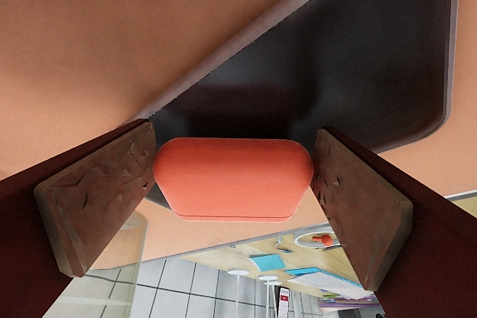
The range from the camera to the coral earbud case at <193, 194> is 6.4 centimetres.
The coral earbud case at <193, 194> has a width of 5.0 centimetres.
